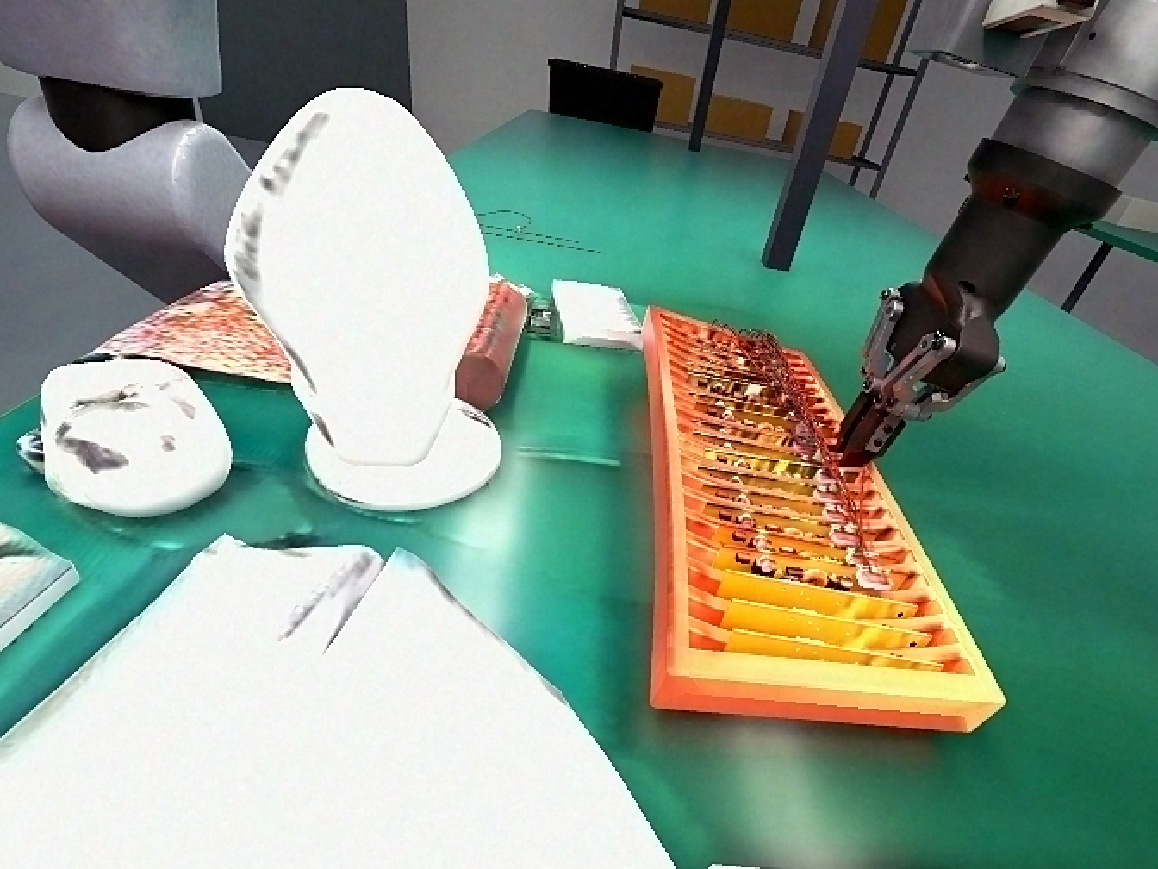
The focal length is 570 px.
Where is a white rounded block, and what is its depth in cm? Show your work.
Location: (147, 464)
Edge pixels: (136, 360), (136, 517)
Span in the image = 517 - 360 = 157 px
Physical span ≈ 8.5 cm
Depth = focal length * physical span / span in the image = 570 * 8.5 / 157 = 30.9 cm
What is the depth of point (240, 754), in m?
0.205
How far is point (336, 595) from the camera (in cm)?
25.9
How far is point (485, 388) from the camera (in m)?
0.422
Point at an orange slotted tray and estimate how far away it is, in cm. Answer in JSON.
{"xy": [724, 683], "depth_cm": 23.5}
